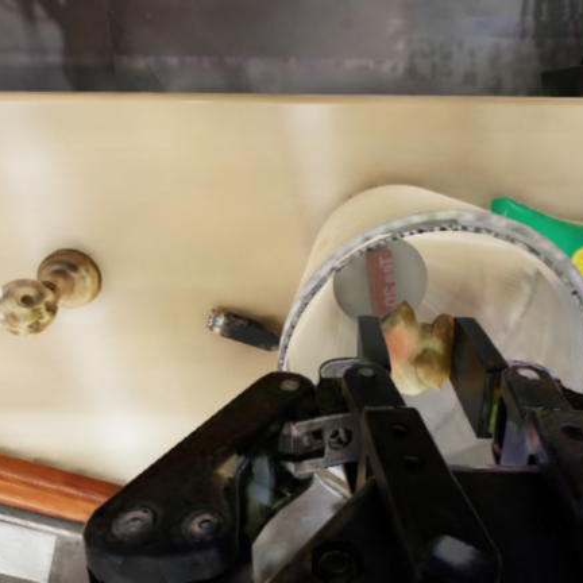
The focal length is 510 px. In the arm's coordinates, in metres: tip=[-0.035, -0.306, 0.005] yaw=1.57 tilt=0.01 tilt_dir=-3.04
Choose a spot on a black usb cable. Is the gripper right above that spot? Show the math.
Black usb cable: pixel (259, 336)
Spot straight below the gripper: (382, 264)
Offset right in the image ≈ -0.064 m
Offset up in the image ≈ -0.040 m
Image right, in the arm's axes = (cos(yaw), sin(yaw)) = (cos(1.57), sin(1.57)) = (0.001, 1.000)
Image up, in the arm's axes = (-sin(yaw), cos(yaw)) = (-1.000, 0.001)
Move = offset right * image right + offset up * image up = -0.064 * (0.001, 1.000) + (-0.040) * (-1.000, 0.001) = (0.040, -0.064) m
Target = tip + move = (-0.035, -0.306) + (0.040, -0.064) = (0.005, -0.370) m
Length of the move = sqrt(0.040^2 + (-0.064)^2) = 0.075 m
Lined up (within 0.02 m)? 0.075 >= 0.02, so no
